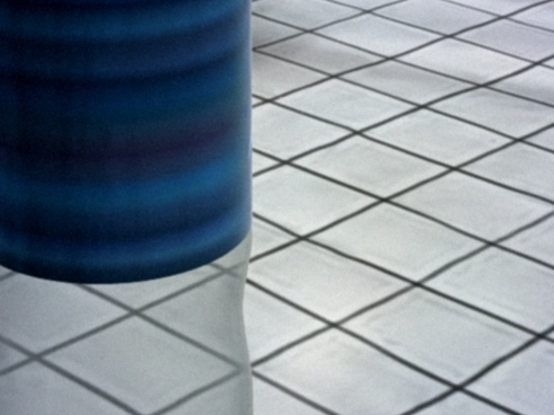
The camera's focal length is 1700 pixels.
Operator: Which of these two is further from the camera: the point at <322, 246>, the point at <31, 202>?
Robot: the point at <322, 246>
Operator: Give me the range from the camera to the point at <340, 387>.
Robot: 19.0 inches
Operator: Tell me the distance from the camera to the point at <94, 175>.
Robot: 12.9 inches
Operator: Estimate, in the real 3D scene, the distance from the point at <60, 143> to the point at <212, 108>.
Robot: 1.2 inches
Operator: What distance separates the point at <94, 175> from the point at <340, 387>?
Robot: 6.8 inches
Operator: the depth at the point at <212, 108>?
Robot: 13.1 inches
